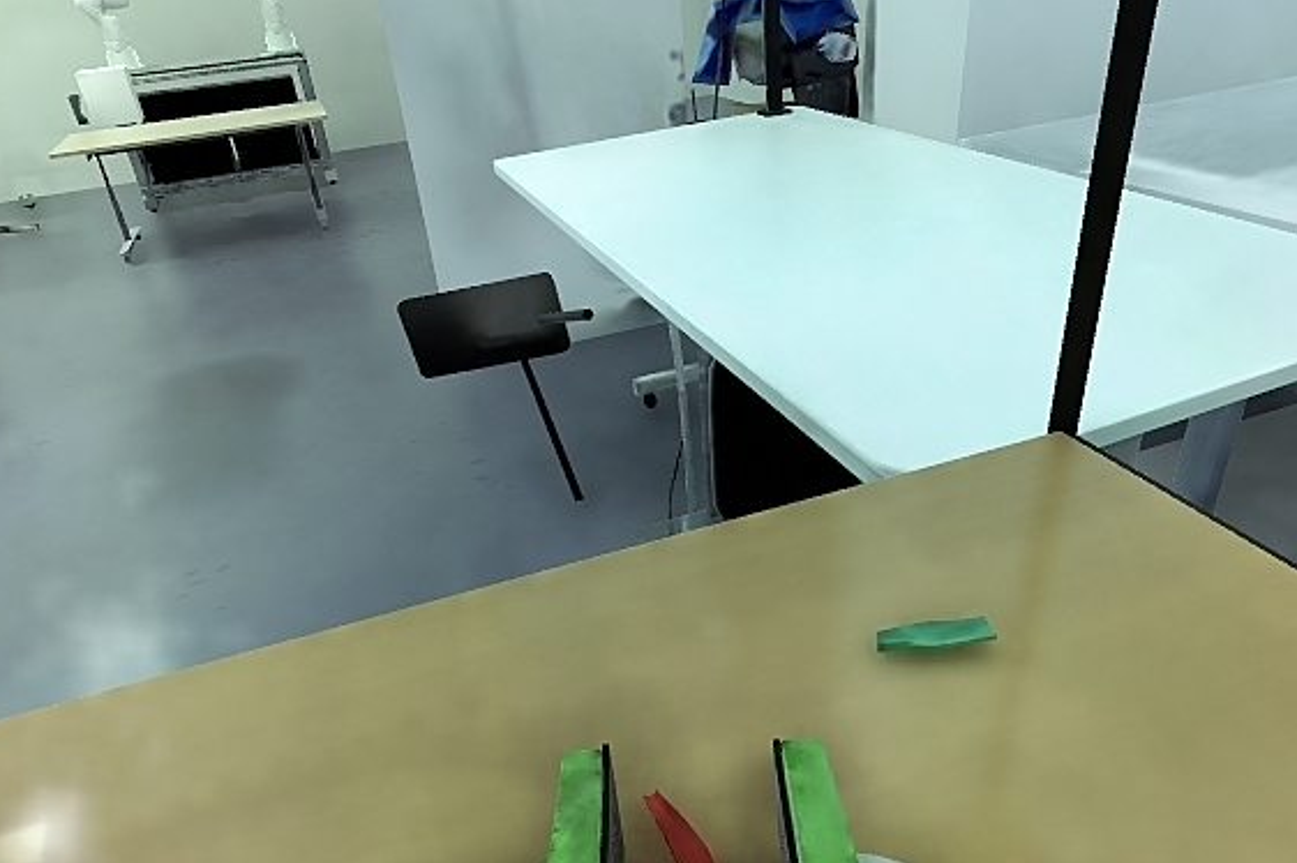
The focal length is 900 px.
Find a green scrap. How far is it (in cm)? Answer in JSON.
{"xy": [921, 633], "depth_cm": 19.7}
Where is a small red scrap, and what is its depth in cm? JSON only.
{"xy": [681, 841], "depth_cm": 15.8}
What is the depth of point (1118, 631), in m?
0.198
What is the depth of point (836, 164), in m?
1.334
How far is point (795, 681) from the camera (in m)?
0.193
